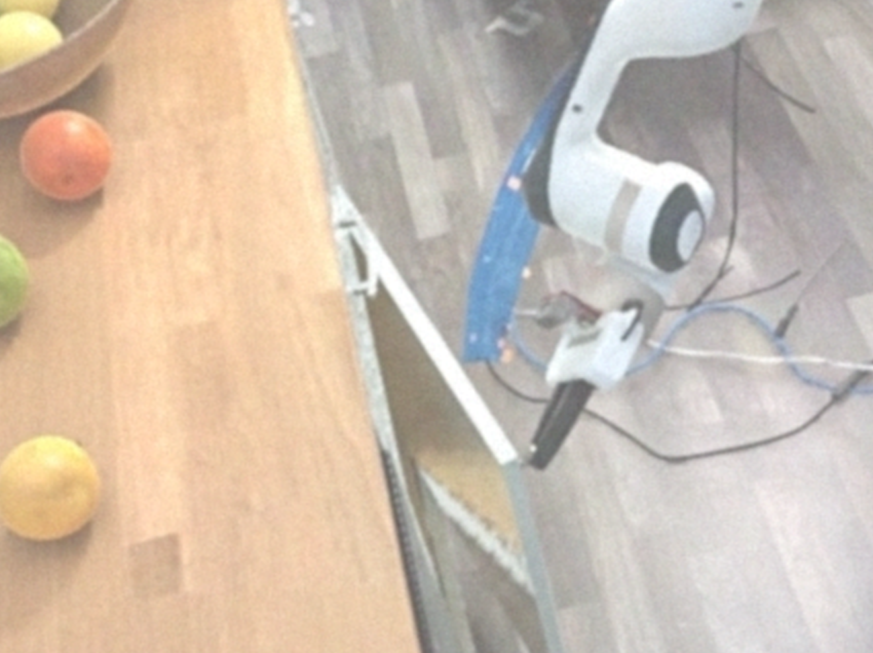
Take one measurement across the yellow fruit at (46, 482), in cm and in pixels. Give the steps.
True span ≈ 7.7 cm
Endpoints: (46, 437), (46, 539)
Span in pixels = 539 - 437 = 102 px
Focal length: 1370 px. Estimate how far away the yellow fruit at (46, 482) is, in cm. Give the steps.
Distance from the camera = focal length · true span / span in pixels = 1370 · 7.7 / 102 = 103.4 cm
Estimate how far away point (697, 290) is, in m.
2.352
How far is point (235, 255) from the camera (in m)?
1.231
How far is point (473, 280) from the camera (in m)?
2.427
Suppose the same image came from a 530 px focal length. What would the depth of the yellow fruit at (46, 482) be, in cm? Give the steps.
Distance from the camera = focal length · true span / span in pixels = 530 · 7.7 / 102 = 40.0 cm
